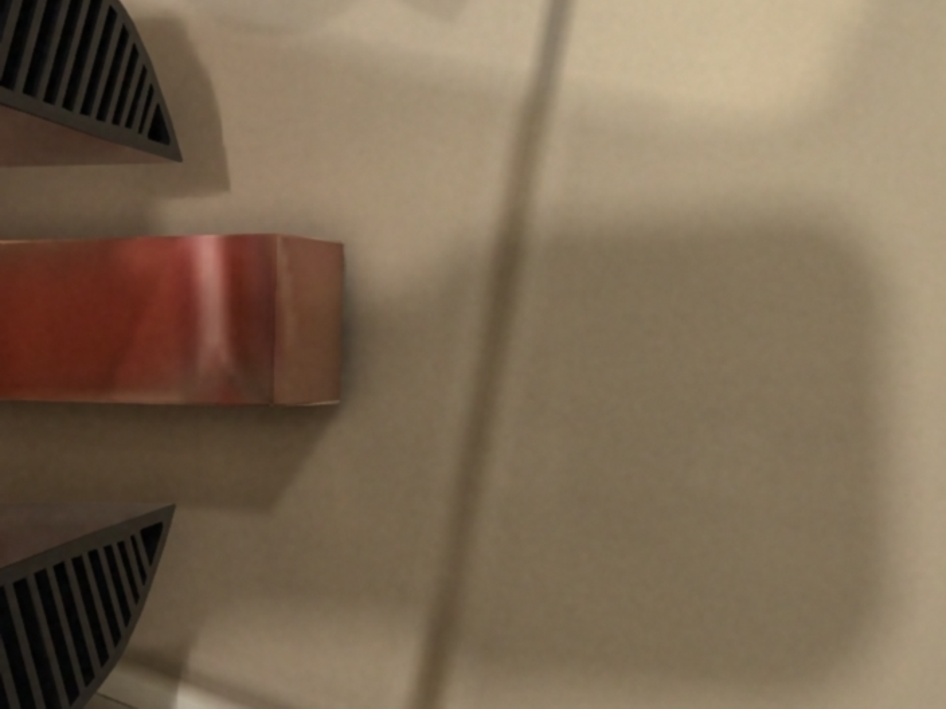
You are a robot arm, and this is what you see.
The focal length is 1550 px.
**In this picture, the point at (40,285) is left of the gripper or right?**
left

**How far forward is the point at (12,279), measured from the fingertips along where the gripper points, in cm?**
roughly 1.2 centimeters

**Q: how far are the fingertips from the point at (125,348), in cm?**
roughly 0.8 centimeters

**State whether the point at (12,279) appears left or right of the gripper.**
left

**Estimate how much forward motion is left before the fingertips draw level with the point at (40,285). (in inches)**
roughly 0.4 inches

